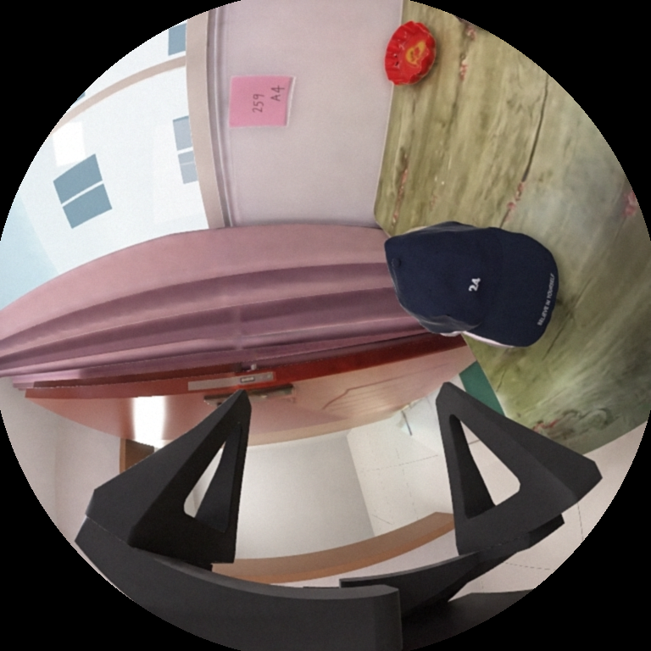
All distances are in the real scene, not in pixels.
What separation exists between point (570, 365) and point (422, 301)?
237 mm

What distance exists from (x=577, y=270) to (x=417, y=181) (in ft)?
1.302

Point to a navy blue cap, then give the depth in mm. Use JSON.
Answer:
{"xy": [457, 292], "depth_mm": 260}

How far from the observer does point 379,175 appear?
0.591 metres

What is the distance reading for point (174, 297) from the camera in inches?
20.95

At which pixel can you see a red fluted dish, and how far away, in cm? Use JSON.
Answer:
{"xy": [406, 75], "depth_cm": 29.7}

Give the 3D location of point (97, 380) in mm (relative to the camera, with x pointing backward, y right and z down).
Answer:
(-491, -761, 183)

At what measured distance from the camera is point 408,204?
0.496 meters

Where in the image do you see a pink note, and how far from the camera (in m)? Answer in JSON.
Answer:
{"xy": [266, 108], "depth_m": 0.378}

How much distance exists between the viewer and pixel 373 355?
0.606 m

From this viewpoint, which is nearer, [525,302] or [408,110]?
[525,302]

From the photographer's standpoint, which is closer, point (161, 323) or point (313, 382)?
point (313, 382)

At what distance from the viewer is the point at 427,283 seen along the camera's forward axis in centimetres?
27.8

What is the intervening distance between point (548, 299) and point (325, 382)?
531 mm

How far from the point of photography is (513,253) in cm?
21.7

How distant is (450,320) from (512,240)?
0.146 m

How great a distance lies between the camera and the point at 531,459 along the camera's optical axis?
0.121 feet

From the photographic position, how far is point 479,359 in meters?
0.359

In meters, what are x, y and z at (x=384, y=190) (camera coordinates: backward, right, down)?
(-0.586, 0.173, -0.397)
